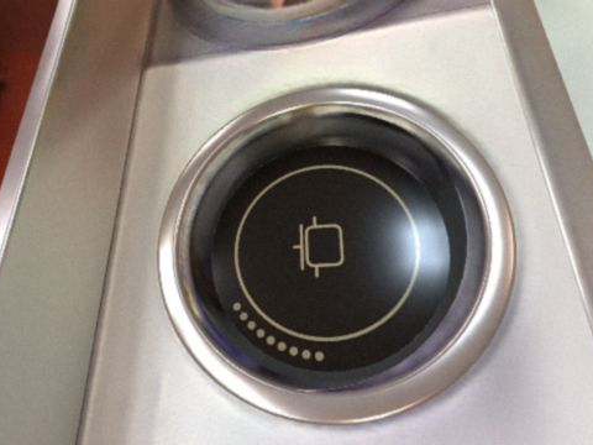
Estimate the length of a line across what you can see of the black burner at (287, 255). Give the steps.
Physical size ≈ 23.2 cm
Edges: (157, 255), (516, 255)
Size in pixels = 516 - 157 = 359 px
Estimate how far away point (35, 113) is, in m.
0.226
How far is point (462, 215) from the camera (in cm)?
24.2
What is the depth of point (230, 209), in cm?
31.2
